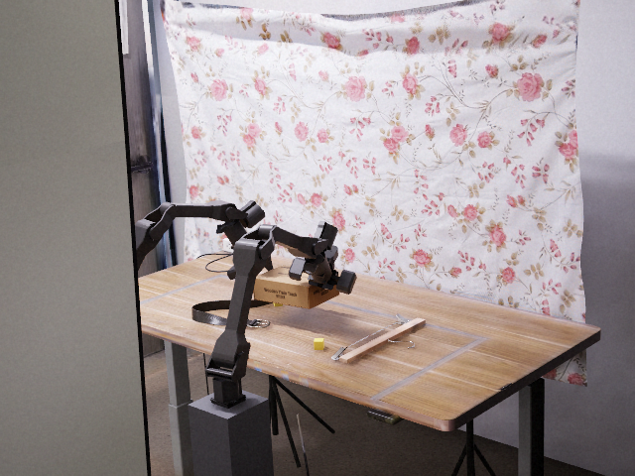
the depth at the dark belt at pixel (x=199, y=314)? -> 3.20 m
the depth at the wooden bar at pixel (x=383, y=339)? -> 2.96 m
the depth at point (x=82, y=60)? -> 1.60 m
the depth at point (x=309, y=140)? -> 3.58 m
